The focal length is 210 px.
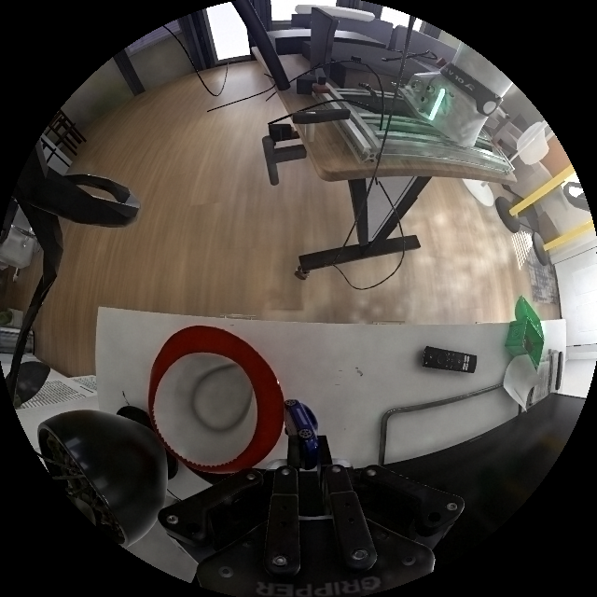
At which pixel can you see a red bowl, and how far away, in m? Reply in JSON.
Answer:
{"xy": [203, 380], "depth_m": 0.324}

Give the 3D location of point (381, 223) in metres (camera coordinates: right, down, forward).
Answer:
(0.270, -0.243, 0.614)

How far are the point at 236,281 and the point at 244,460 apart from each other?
0.857 metres

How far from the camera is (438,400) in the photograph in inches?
12.45

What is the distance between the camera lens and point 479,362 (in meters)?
0.332

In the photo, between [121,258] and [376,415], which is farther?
[121,258]

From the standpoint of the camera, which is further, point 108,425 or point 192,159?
point 192,159

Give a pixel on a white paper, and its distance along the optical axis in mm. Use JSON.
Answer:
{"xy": [519, 378], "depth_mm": 304}

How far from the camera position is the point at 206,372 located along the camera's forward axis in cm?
32.4

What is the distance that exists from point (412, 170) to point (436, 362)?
0.355 metres

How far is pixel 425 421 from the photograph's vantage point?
1.028ft

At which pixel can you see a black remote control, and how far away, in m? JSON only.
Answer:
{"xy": [441, 355], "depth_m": 0.318}

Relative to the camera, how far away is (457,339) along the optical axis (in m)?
0.342

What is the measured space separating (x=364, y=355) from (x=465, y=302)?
1.096 m

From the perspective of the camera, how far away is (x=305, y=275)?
941mm

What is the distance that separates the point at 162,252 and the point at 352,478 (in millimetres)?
1287

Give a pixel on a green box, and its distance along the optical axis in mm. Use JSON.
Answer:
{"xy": [512, 343], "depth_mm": 309}

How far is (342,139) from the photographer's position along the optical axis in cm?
29.9

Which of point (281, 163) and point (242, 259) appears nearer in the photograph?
point (242, 259)

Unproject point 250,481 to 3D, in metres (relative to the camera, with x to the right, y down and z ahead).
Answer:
(-0.024, 0.090, 0.073)

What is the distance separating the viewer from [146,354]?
13.08 inches
